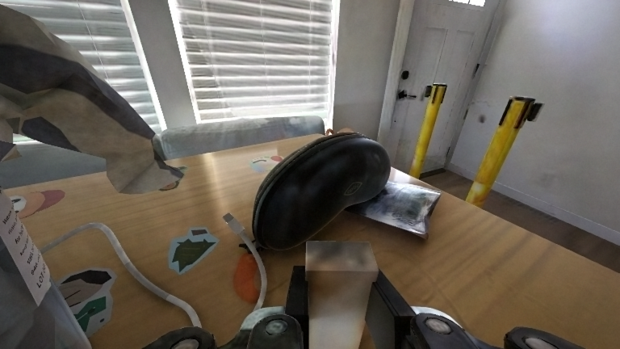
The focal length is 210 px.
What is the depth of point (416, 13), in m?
1.459
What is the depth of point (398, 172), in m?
0.315
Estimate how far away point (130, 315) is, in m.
0.135
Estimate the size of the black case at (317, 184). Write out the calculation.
Physical size ~ 13.6 cm
Edge pixels: (251, 227), (380, 144)
Size in the image = sqrt((380 - 251)**2 + (227 - 144)**2) = 153 px
